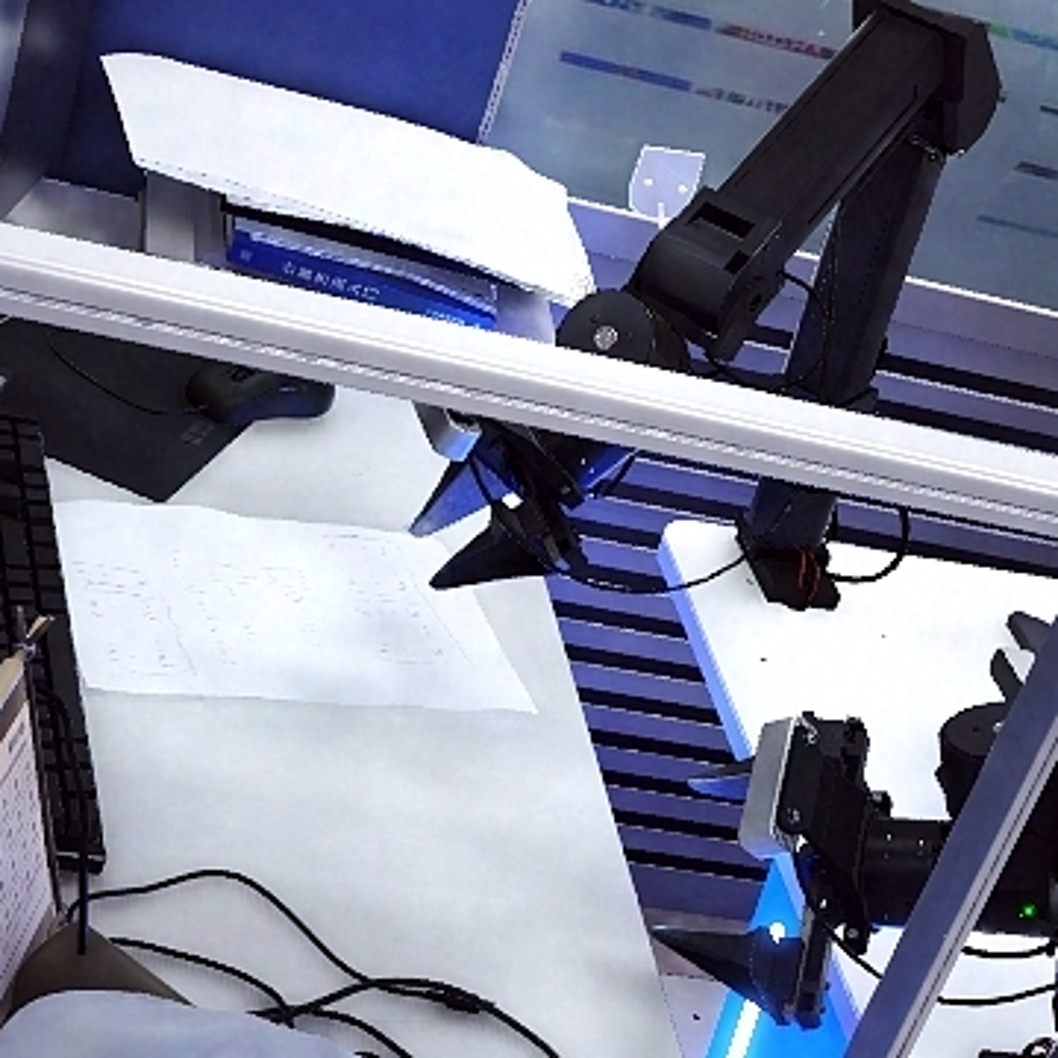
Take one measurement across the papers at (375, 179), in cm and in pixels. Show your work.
Real span ≈ 40.0 cm
Edge pixels: (115, 99), (581, 243)
Span in pixels = √((581 − 115)² + (243 − 99)²) = 488 px
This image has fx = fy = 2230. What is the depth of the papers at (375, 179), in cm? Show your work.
Depth = focal length × real span ÷ span in pixels = 2230 × 40.0 ÷ 488 = 182.8 cm
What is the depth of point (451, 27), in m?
1.955
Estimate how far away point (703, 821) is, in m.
2.526
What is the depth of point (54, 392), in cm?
161.8
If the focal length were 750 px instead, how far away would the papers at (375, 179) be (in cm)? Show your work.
Depth = focal length × real span ÷ span in pixels = 750 × 40.0 ÷ 488 = 61.5 cm
